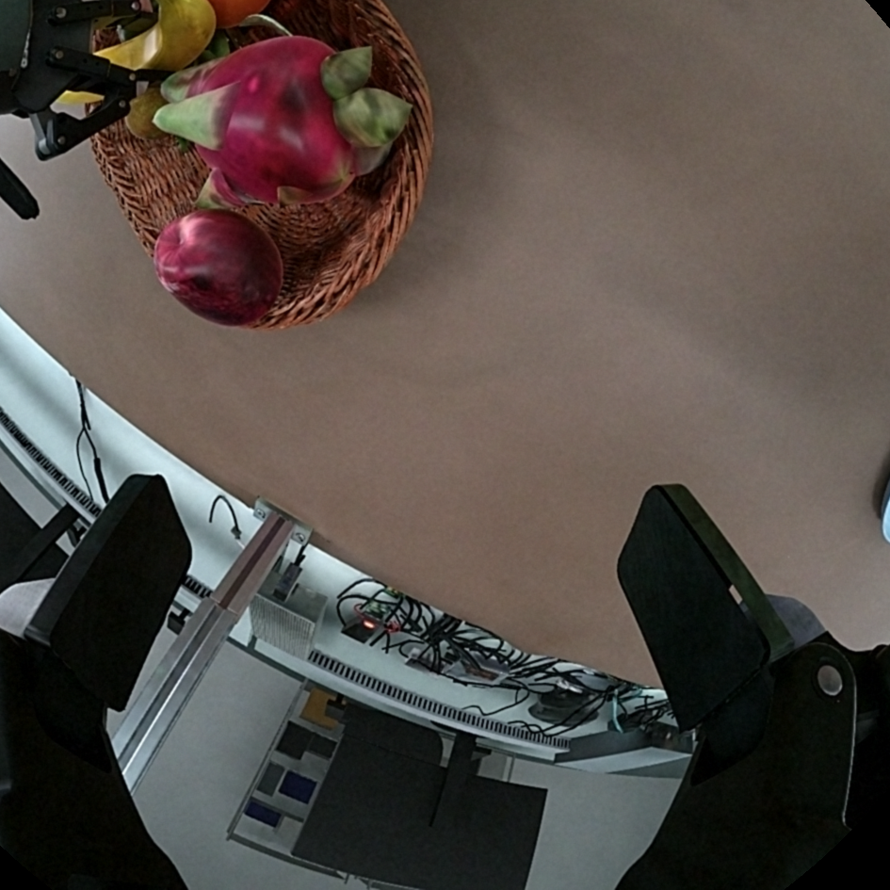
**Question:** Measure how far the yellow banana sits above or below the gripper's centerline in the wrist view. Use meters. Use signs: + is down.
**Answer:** -0.169

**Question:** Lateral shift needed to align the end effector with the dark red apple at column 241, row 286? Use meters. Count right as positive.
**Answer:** -0.100

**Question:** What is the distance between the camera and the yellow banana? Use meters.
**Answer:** 0.141

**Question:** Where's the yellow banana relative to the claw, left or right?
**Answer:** left

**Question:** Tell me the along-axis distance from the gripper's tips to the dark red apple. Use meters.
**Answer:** 0.166

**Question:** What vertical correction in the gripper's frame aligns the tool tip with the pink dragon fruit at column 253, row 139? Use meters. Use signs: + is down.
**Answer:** -0.086

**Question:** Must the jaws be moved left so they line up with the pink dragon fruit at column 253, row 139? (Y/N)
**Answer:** Y

